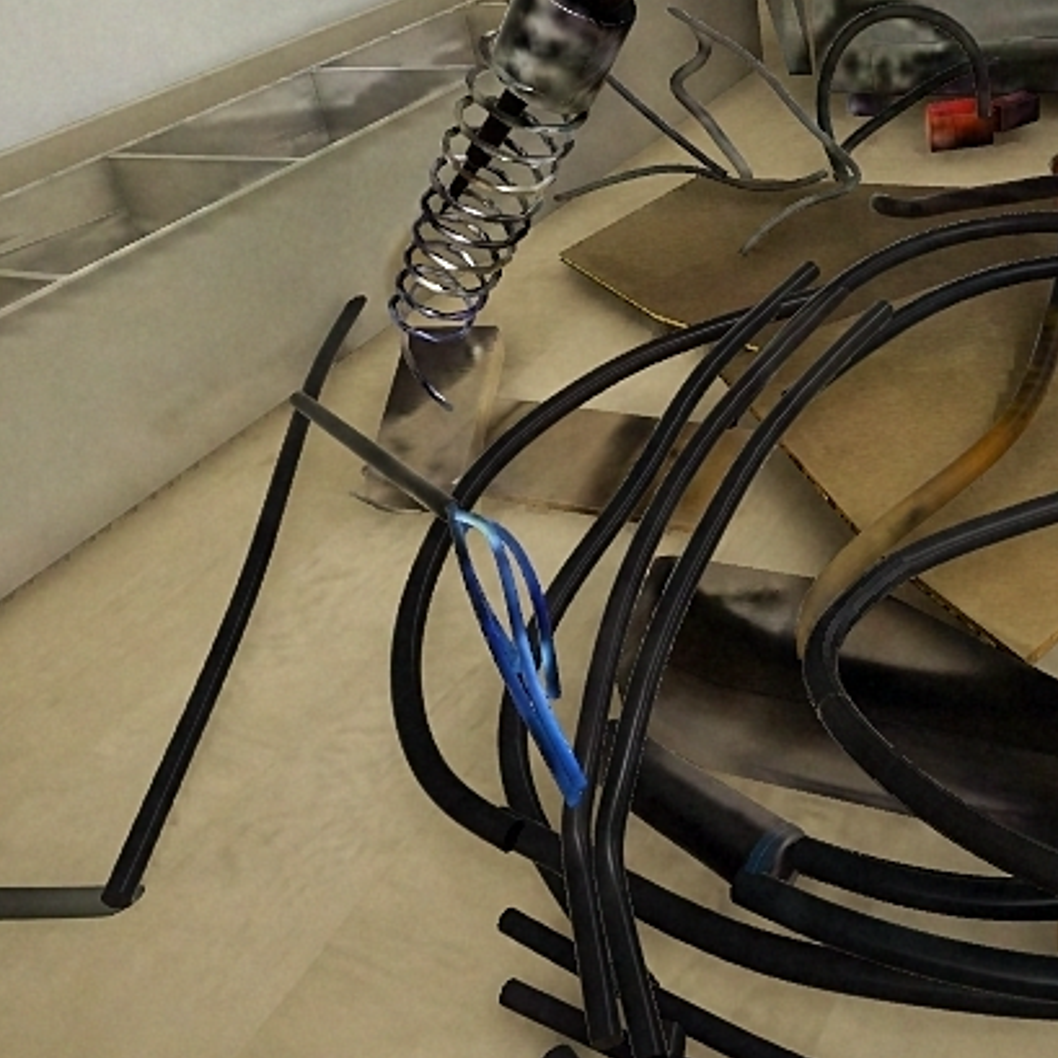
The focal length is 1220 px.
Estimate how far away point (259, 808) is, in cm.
25.7
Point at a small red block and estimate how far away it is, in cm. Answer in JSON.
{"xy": [945, 117], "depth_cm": 53.7}
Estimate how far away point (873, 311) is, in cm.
28.8
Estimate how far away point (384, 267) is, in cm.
45.6
